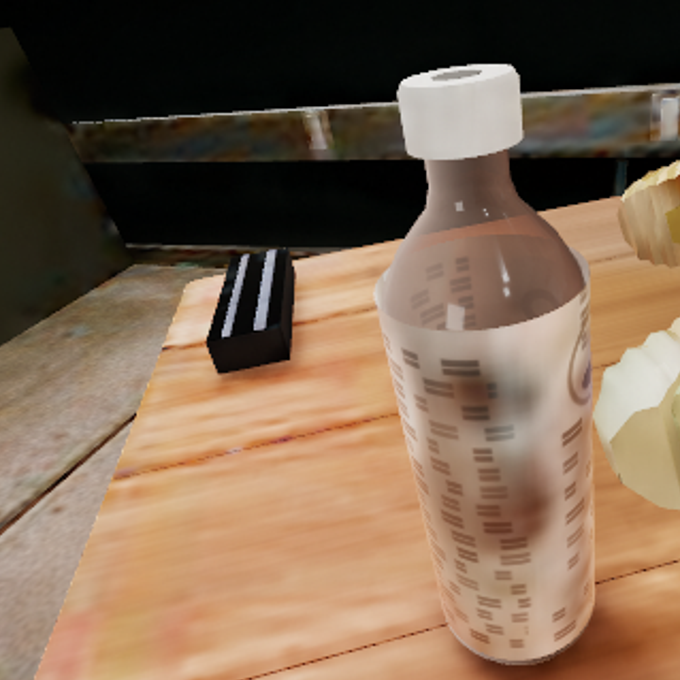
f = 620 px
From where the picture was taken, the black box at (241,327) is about 489 mm away.
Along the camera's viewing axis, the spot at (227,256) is 2054 mm out.
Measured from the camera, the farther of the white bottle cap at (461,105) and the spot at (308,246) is the spot at (308,246).
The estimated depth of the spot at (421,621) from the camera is 268 mm.
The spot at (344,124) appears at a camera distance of 1494 mm.
